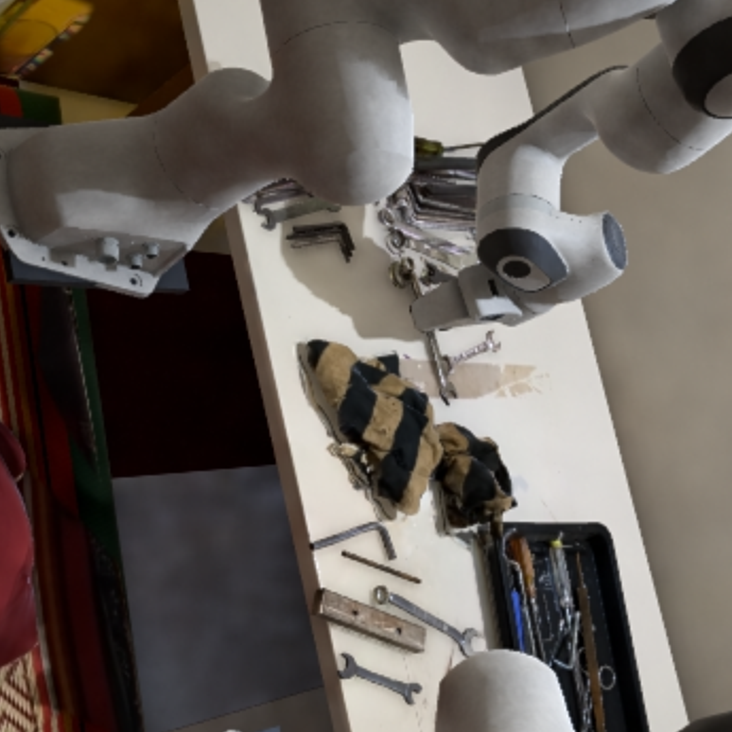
- Based on this photo, what's the distance between the rectangular block @ x=359, y=612 and the spot at pixel x=399, y=421?
- About 23 centimetres.
- Of the spot at pixel x=444, y=690 and the rectangular block @ x=359, y=612, is the latter farther from the camera?
- Yes.
- Along the viewing direction, how far away is the spot at pixel x=291, y=686?
- About 164 centimetres.
